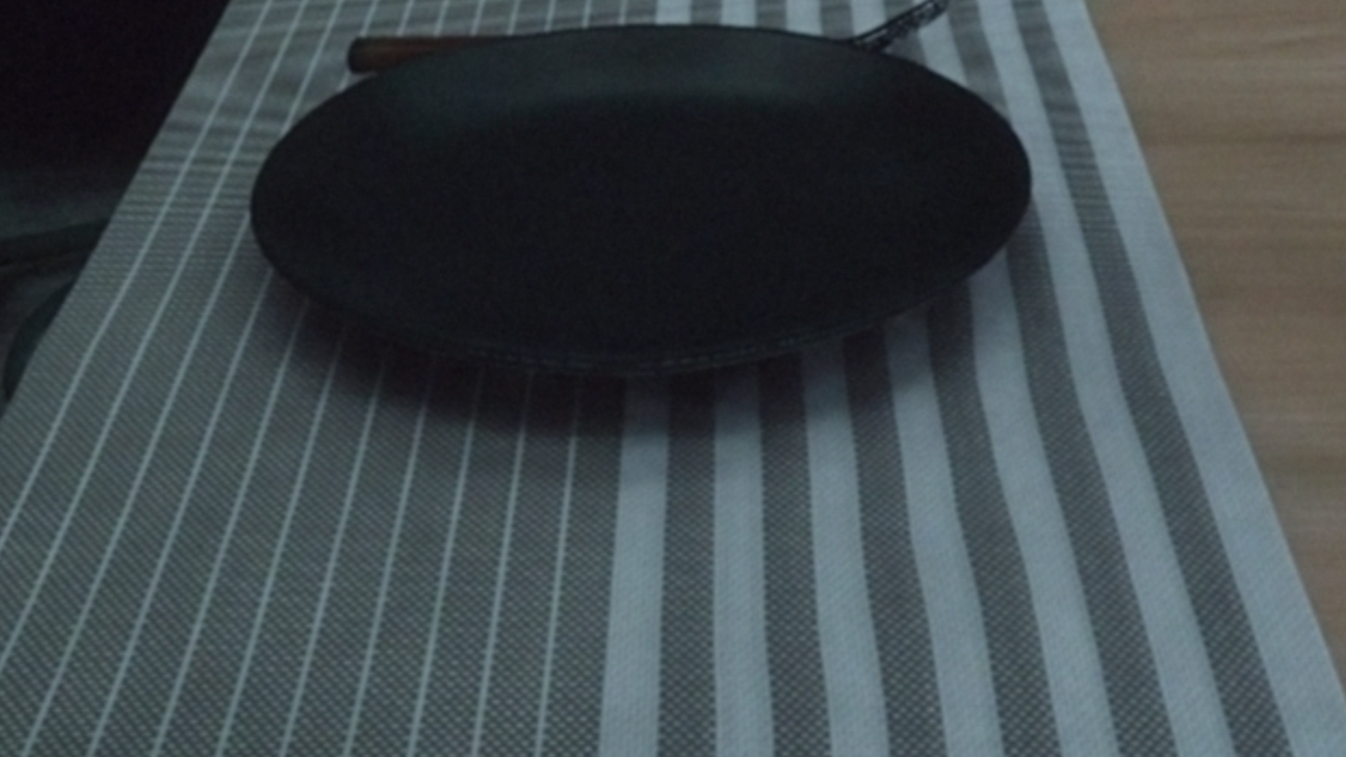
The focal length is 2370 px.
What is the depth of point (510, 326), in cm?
60.1
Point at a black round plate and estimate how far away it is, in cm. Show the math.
Location: (829, 226)
Opposite edges: (249, 199), (1029, 199)
Apparent size = 1029 − 249 = 780 px
Real size ≈ 20.9 cm
Distance from the camera = focal length × real size ÷ apparent size = 2370 × 20.9 ÷ 780 = 63.5 cm
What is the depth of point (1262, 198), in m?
0.694
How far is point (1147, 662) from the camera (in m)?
0.492
